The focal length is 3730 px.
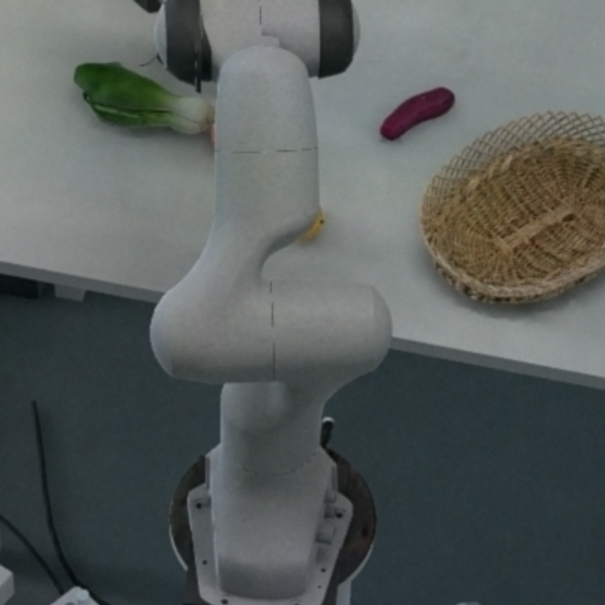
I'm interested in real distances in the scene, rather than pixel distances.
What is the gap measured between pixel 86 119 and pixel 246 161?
718 millimetres

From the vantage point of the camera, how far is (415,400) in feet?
17.296

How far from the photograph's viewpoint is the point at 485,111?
181.58 inches

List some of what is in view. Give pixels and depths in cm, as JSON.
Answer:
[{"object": "purple eggplant", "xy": [400, 116], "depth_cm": 457.1}, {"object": "brown wicker basket", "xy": [575, 224], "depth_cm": 449.8}]

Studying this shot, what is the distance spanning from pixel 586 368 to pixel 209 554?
1.695 feet

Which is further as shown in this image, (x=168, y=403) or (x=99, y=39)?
(x=168, y=403)

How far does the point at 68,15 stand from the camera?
15.416 feet

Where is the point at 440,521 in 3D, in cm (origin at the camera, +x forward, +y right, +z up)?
(514.6, 19.1, -30.3)

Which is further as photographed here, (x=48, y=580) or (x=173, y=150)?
(x=48, y=580)

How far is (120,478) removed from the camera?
5183 mm

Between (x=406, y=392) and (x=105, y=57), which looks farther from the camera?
(x=406, y=392)

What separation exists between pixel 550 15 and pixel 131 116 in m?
0.563

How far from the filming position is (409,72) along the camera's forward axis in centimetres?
464.9

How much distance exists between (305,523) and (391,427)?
3.673 feet

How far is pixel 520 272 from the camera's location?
14.607ft

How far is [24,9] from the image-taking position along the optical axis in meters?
4.704

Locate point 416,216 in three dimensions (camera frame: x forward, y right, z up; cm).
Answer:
(450.9, 13.8, 10.4)

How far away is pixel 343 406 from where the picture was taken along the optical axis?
526.4 cm
